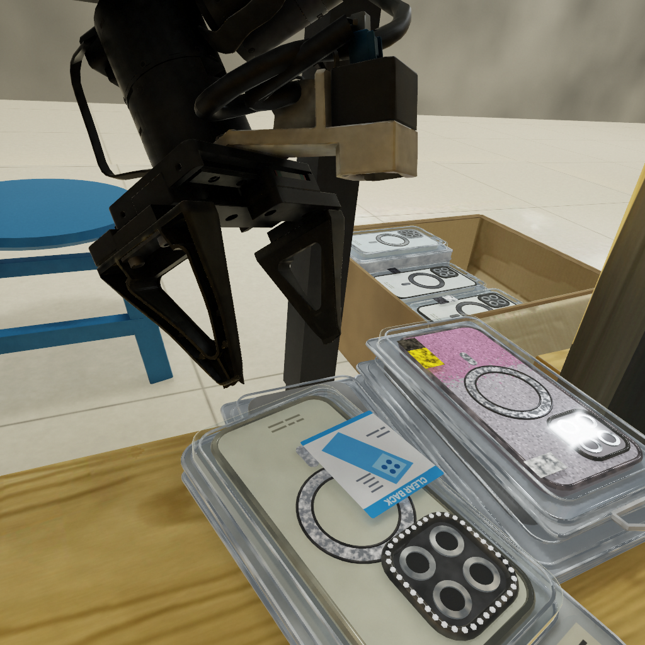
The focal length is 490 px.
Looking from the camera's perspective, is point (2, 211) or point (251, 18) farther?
point (2, 211)

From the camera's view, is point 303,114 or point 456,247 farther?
point 456,247

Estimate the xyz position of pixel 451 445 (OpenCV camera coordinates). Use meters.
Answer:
(0.075, 0.072, 0.288)

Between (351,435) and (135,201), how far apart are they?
160mm

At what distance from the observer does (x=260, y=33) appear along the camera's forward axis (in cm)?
24.7

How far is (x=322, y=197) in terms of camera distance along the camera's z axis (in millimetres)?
288

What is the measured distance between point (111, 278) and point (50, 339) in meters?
0.440

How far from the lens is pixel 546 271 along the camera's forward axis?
2.765 ft

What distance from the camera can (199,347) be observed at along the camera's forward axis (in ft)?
0.720

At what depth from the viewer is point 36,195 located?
27.15 inches

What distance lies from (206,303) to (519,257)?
31.56 inches

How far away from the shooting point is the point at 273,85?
218mm

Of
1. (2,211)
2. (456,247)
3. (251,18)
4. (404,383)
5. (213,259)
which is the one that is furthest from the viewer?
(456,247)

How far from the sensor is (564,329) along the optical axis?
2.140 ft

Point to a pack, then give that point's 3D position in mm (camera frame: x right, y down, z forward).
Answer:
[374,245], at (82, -121, 779)

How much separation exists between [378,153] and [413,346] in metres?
0.178

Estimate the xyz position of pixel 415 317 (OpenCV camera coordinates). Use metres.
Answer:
(0.109, -0.006, 0.577)

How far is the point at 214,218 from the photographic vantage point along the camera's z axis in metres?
0.205
